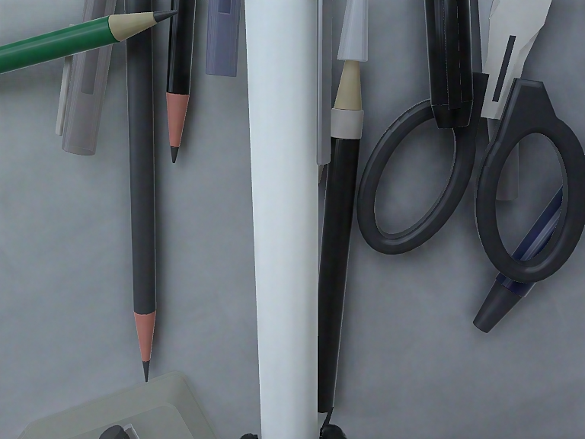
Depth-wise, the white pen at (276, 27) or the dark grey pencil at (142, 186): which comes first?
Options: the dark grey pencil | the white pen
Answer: the white pen
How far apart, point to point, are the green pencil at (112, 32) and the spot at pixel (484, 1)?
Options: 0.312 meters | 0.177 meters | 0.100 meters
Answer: 0.100 meters
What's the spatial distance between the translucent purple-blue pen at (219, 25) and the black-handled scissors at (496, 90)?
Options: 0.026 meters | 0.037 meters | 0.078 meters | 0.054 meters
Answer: 0.078 meters
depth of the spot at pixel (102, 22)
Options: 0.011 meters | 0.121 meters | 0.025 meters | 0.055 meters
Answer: 0.121 meters
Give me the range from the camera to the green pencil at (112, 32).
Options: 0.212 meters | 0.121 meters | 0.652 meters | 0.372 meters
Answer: 0.121 meters
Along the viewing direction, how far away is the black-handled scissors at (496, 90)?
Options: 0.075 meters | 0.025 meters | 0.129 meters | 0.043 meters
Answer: 0.129 meters
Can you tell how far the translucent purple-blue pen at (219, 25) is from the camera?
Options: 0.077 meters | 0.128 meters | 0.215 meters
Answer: 0.128 meters
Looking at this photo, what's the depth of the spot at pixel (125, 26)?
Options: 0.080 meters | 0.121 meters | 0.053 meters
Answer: 0.121 meters
